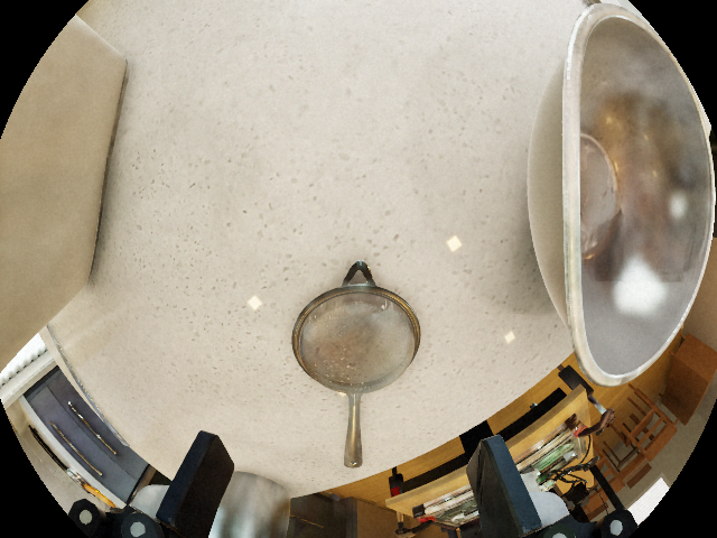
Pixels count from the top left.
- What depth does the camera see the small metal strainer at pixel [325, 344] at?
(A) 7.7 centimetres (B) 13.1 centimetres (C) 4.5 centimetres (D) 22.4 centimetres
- B
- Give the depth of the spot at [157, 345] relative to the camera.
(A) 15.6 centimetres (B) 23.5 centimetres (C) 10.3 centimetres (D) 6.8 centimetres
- A
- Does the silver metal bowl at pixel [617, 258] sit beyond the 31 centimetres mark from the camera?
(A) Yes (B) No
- B
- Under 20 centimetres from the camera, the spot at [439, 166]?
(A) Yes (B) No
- A
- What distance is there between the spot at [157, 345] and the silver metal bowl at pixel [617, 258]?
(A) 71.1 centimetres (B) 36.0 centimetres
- B
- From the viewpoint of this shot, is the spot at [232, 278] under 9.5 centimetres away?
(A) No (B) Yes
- A
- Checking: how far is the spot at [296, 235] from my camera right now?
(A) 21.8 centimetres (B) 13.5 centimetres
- B
